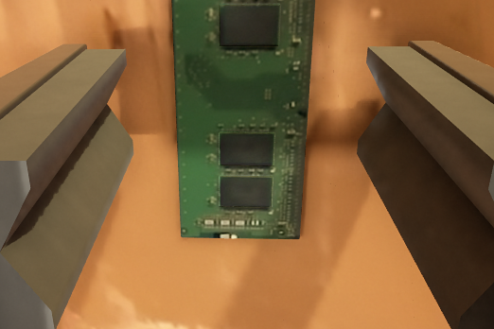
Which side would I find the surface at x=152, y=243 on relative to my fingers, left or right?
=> Left
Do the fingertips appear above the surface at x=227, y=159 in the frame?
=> Yes
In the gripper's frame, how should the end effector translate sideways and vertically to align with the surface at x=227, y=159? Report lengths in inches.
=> 0.1 inches to the left / 0.6 inches down
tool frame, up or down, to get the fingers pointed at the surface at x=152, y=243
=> Down
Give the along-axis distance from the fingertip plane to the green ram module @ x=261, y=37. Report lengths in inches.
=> Approximately 0.4 inches
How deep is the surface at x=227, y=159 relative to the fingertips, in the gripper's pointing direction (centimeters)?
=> Approximately 1.0 centimeters
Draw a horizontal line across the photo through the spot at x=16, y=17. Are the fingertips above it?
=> No
